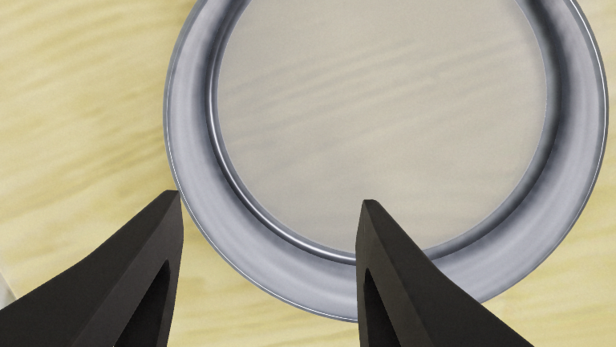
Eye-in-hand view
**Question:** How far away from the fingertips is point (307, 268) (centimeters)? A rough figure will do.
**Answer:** 12 cm.

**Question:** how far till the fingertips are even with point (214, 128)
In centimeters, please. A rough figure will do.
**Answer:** 10 cm.

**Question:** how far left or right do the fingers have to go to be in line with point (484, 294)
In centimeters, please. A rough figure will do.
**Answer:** 7 cm right.

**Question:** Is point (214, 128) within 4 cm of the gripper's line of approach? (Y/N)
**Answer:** N.

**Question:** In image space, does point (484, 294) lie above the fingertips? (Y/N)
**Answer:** N.

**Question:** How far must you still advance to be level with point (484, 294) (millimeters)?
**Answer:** 38 mm.

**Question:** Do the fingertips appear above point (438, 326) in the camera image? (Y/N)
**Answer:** Y.

